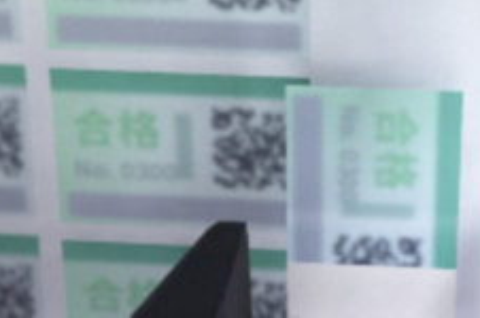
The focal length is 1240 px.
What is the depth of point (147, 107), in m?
0.124
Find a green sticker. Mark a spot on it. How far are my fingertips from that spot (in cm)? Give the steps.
Where the fingertips would meet: pixel (383, 274), depth: about 11.5 cm
Green sticker: pixel (360, 261), depth: about 12.6 cm
Forward = object depth - fingertip depth = 12.6 - 11.5 = 1.1 cm
Right of the fingertips: about -0.2 cm
Down from the fingertips: about 0.1 cm
Straight-line distance = sqrt(forward^2 + right^2 + down^2) = sqrt(1.1^2 + (-0.2)^2 + 0.1^2) = 1.1 cm
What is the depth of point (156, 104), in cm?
12.3
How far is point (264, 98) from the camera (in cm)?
12.3
